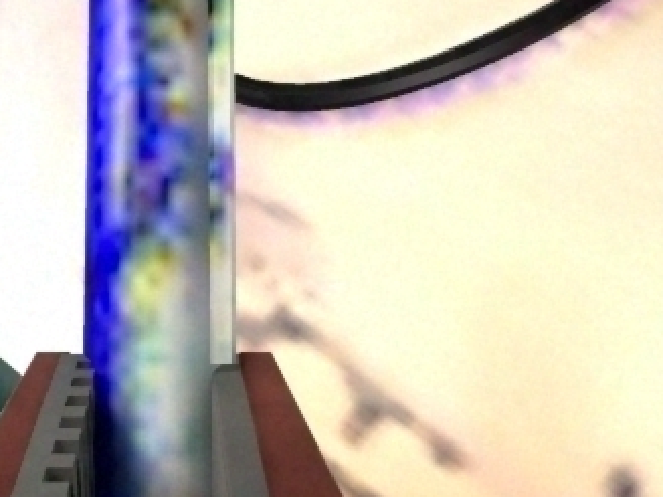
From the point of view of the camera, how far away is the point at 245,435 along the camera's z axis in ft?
0.199

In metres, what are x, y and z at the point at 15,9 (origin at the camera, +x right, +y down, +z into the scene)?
(-0.069, -0.053, 0.149)

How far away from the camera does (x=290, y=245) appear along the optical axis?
0.143 meters

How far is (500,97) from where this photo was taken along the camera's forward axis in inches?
6.10

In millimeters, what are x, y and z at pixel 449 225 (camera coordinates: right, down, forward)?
(21, -4, 148)

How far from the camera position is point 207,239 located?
0.242ft

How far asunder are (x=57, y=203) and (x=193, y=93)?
0.078 meters

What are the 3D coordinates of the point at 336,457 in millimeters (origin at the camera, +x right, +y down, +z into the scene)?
(0, 39, 135)

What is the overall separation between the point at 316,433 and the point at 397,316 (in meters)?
0.027

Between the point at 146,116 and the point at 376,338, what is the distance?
0.263 feet

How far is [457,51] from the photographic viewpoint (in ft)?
0.478

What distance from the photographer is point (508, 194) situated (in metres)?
0.150

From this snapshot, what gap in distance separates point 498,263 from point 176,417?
0.092 metres

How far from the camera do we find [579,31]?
0.160 meters

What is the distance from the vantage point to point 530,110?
15.5cm

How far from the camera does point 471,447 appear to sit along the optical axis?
138mm
